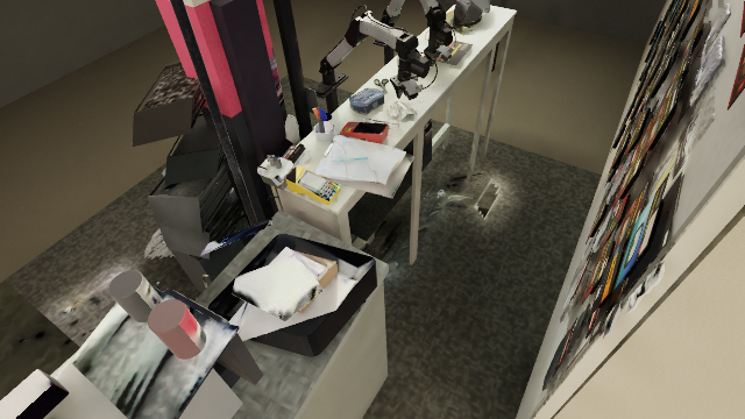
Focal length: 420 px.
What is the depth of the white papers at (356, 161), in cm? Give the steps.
True size: about 29.3 cm
Edges: (324, 153), (393, 170)
Apparent size = sqrt((393 - 324)^2 + (170 - 153)^2) = 71 px
Depth = focal length * true size / apparent size = 420 * 29.3 / 71 = 173.3 cm
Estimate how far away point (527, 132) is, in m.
3.633
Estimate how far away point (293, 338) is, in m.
1.215
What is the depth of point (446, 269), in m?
2.740
